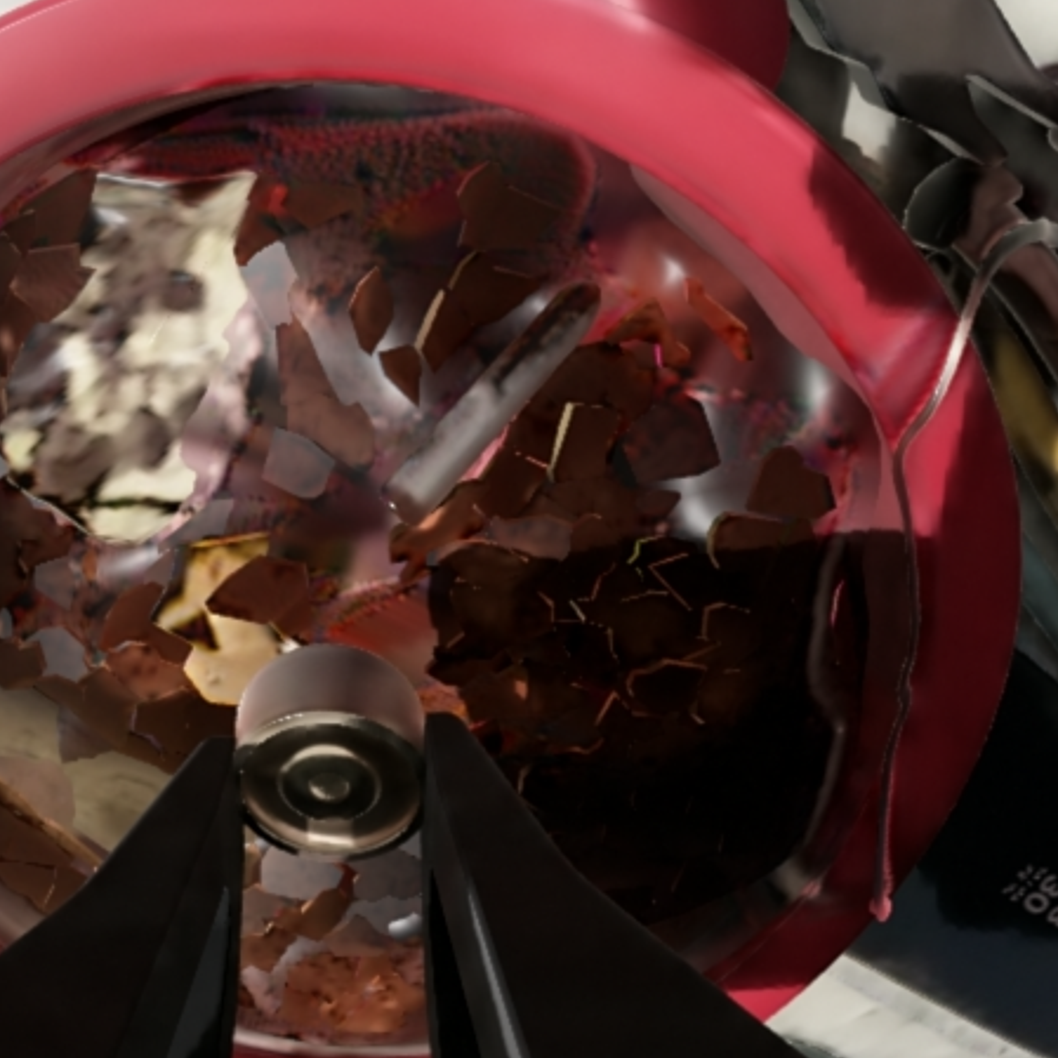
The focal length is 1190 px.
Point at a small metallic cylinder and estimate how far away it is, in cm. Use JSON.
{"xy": [295, 745], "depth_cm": 10.6}
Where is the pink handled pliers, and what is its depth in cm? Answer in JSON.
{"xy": [903, 67], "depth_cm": 17.3}
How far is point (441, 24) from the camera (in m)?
0.125
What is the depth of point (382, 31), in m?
0.126
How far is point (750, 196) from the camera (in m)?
0.130
